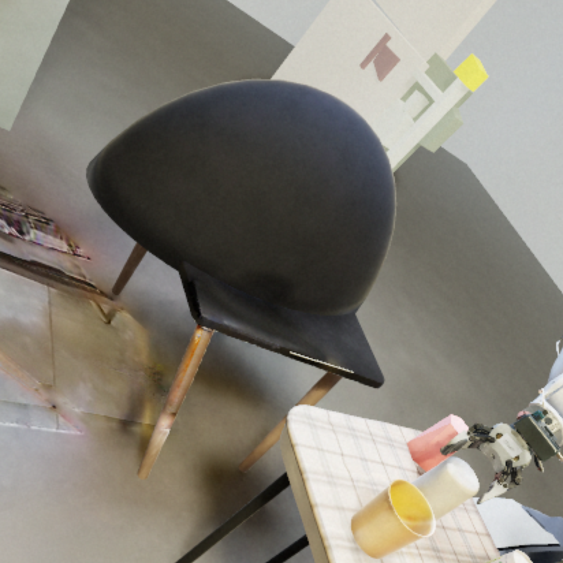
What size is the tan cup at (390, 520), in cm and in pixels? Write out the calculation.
Real size: about 11.8 cm
Opposite edges: (358, 543), (425, 498)
Apparent size = sqrt((425 - 358)^2 + (543 - 498)^2) = 81 px
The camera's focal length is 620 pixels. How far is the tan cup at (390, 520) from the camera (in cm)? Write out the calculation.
Depth = focal length * real size / apparent size = 620 * 11.8 / 81 = 90.3 cm
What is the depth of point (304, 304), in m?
1.341
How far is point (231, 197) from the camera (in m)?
1.151
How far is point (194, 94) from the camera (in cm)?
117.7
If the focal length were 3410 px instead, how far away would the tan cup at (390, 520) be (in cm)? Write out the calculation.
Depth = focal length * real size / apparent size = 3410 * 11.8 / 81 = 496.8 cm
